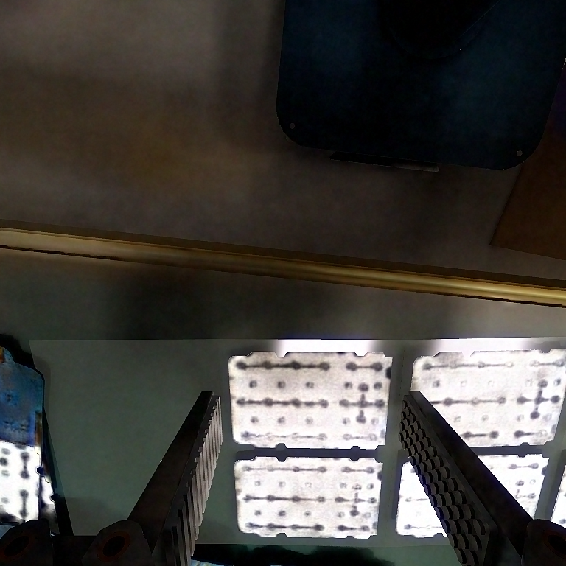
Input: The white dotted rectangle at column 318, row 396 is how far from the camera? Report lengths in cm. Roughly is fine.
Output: roughly 14 cm
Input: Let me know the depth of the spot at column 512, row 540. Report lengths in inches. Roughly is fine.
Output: roughly 3 in
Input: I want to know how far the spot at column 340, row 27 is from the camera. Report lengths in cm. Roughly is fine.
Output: roughly 56 cm
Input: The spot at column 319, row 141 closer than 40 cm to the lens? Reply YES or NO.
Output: NO
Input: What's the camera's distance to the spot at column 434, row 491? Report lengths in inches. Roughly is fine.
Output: roughly 4 in
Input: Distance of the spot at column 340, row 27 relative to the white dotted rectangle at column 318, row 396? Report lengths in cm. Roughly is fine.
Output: roughly 67 cm
